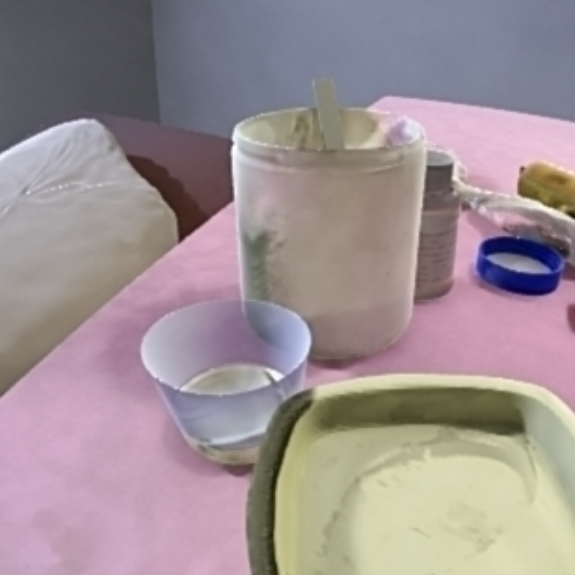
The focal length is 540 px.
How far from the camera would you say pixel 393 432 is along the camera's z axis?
144mm

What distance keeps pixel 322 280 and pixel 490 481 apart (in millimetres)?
171

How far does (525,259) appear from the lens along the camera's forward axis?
16.37 inches

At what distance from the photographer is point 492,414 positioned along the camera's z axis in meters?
0.14

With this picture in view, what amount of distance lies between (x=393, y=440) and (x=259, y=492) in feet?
0.15

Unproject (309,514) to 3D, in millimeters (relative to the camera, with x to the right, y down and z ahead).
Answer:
(5, 54, 121)

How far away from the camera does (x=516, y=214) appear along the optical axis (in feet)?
1.41

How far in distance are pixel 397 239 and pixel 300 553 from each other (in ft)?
0.66

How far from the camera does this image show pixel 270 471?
0.12 metres

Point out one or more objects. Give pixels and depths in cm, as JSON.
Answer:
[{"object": "large white container", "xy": [350, 205], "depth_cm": 26.5}, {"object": "blue jar lid", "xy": [536, 276], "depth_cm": 36.2}, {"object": "translucent cup", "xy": [218, 430], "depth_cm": 22.7}]

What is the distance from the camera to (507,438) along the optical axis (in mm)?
139

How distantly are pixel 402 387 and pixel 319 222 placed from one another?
0.14m

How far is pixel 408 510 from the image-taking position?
0.395 feet

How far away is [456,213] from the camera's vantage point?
34.5cm

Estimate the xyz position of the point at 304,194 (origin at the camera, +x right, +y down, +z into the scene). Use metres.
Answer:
(0.008, -0.046, 0.264)
